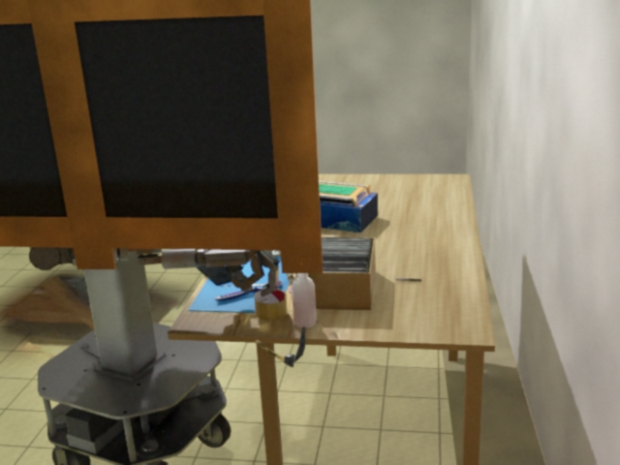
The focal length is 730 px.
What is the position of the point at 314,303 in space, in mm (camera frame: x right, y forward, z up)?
(11, 1790, -174)

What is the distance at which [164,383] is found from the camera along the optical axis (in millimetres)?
2322

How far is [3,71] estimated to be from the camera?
1437 mm

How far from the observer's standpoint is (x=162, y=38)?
1366mm

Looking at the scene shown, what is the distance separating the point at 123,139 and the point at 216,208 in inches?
9.03

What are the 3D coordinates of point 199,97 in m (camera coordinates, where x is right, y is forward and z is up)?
(-0.212, 1.399, 0.258)

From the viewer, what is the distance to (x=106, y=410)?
2.200 m

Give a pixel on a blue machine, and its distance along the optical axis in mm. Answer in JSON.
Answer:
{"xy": [354, 220], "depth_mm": 2333}

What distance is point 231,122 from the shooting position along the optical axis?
1408mm

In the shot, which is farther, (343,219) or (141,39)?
(343,219)

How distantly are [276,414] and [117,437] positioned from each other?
710 mm

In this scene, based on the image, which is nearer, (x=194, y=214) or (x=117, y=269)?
(x=194, y=214)

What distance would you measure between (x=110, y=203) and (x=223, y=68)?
38.0 cm

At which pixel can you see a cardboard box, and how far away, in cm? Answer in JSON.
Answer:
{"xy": [355, 295], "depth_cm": 185.9}

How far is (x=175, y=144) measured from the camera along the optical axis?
144.2 centimetres

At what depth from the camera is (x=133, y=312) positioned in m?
2.311

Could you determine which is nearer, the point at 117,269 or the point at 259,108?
the point at 259,108

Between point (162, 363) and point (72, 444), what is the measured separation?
0.371 meters

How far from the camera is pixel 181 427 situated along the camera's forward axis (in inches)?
94.22
